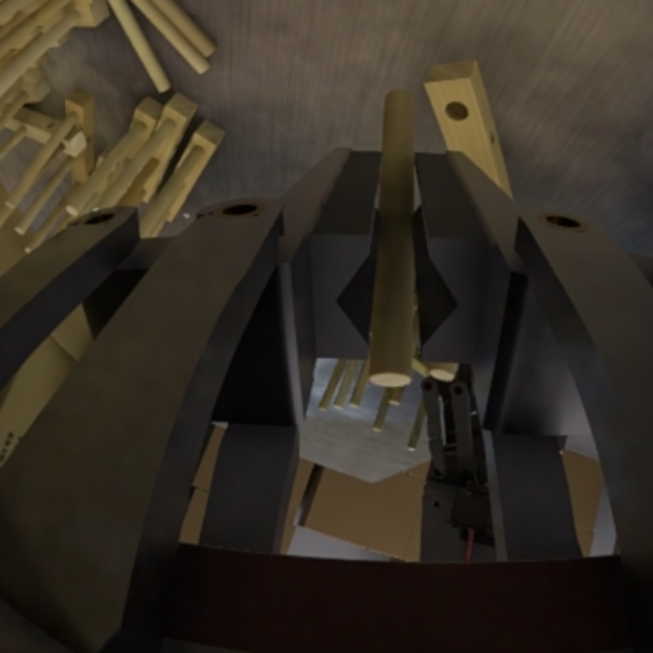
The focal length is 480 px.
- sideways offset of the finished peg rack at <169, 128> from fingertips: 14.9 cm left
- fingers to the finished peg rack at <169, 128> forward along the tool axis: 18.9 cm
